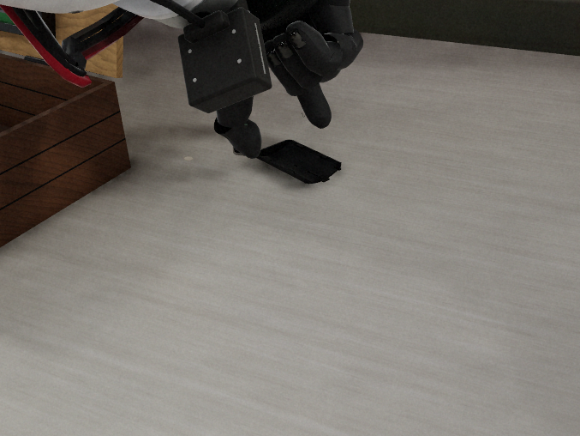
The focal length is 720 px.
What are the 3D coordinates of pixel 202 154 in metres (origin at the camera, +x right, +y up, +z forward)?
(-0.065, 0.047, 0.535)

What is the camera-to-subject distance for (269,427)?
1.033 feet

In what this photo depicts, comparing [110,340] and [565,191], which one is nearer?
[110,340]

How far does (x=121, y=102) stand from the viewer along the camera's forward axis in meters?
0.622

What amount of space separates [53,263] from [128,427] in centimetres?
14.4

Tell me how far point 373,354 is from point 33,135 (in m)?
0.247

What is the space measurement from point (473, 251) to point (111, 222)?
22.5 cm

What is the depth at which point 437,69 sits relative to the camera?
2.132 ft

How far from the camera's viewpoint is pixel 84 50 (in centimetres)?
34.4

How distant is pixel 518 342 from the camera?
1.155 ft

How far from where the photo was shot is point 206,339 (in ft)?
1.196

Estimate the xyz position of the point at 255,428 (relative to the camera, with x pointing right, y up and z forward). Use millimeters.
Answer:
(-15, -92, 315)

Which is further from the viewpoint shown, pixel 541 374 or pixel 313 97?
pixel 313 97

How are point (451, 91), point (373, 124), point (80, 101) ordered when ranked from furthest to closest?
point (451, 91), point (373, 124), point (80, 101)

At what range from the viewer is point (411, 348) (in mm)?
352

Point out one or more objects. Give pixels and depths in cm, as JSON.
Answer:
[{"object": "black battery cover", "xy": [306, 171], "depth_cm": 50.3}]

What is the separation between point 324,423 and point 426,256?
0.137 meters

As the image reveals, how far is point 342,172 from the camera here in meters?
0.501
